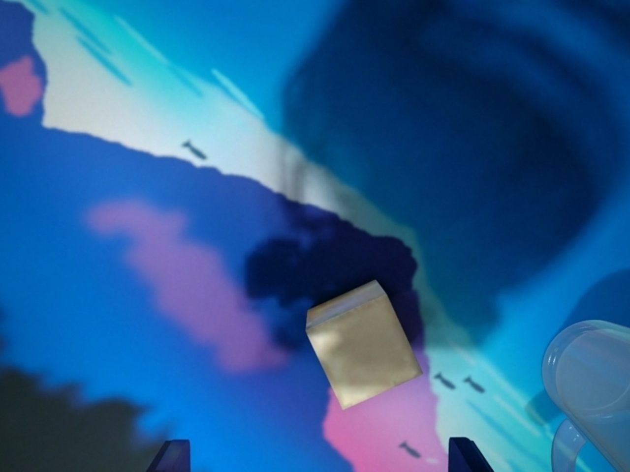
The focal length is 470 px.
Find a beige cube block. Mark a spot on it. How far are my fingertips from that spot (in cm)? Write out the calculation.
Where the fingertips would meet: pixel (318, 446), depth ≈ 16.7 cm
Beige cube block: pixel (352, 329), depth ≈ 26.2 cm
Forward = object depth - fingertip depth = 26.2 - 16.7 = 9.5 cm
Right of the fingertips ≈ 1.9 cm
Down from the fingertips ≈ -2.3 cm
Straight-line distance = sqrt(forward^2 + right^2 + down^2) = sqrt(9.5^2 + 1.9^2 + (-2.3)^2) = 10.0 cm
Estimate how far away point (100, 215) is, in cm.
31.0
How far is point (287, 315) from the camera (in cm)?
31.3
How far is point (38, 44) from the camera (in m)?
0.303
